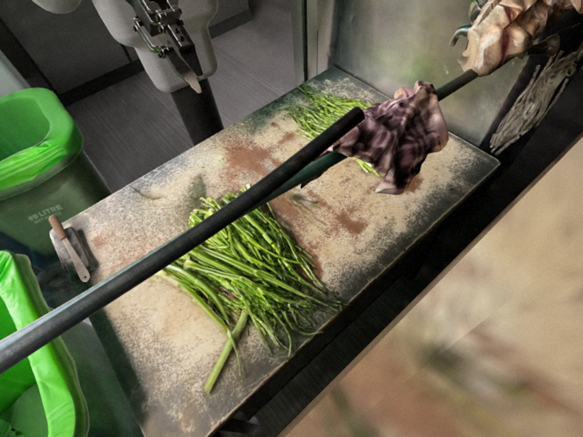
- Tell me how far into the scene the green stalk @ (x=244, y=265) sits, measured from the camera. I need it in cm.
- 69.8 centimeters, roughly.
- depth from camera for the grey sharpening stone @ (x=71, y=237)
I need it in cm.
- Depth: 81.4 centimeters.
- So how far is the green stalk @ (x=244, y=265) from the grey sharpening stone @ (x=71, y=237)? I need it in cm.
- That's roughly 44.9 centimeters.
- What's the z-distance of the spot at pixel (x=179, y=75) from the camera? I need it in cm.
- Around 42.0 centimeters.
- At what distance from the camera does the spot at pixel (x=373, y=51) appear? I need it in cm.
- Depth: 99.8 centimeters.
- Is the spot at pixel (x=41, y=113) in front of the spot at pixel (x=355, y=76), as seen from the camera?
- nope
